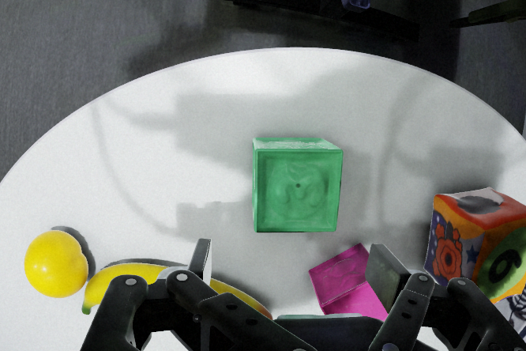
From the wrist camera view, is the yellow fruit at (54, 256) on the gripper's left side?
1: Yes 2: No
=> 1
Pixel (50, 296) and the green block at (287, 182), which one is more close to the robot fingers?
1: the green block at (287, 182) 2: pixel (50, 296)
=> 1
How far am I from pixel (46, 226), measured at the fingertips?
1: 16.8 inches 2: 9.1 inches
=> 2
Work out how much the end effector should move sideways and vertically to point at pixel (398, 115).
1: 3.9 inches to the left, 2.9 inches up 2: 3.9 inches to the right, 2.9 inches down 3: 3.9 inches to the right, 2.9 inches up 4: 3.9 inches to the left, 2.9 inches down
=> 3
Question for the scene: gripper goes 0.9 inches ahead in its facing direction — is the yellow fruit at (54, 256) still beyond it?
1: No 2: Yes
=> 2
